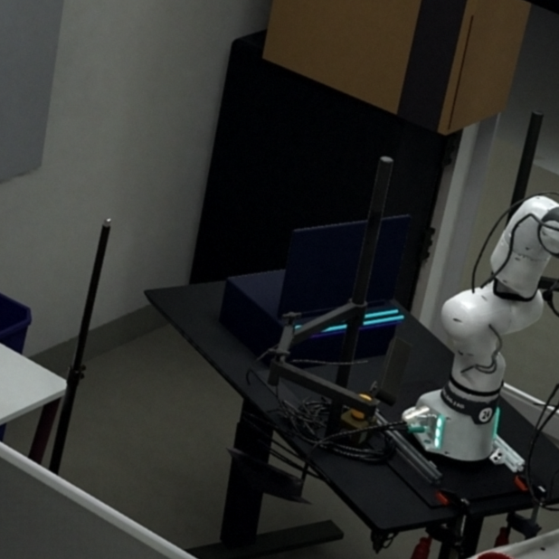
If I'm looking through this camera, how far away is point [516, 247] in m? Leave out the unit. 4.63
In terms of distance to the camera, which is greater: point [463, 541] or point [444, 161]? point [444, 161]
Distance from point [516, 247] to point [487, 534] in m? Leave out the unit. 1.75
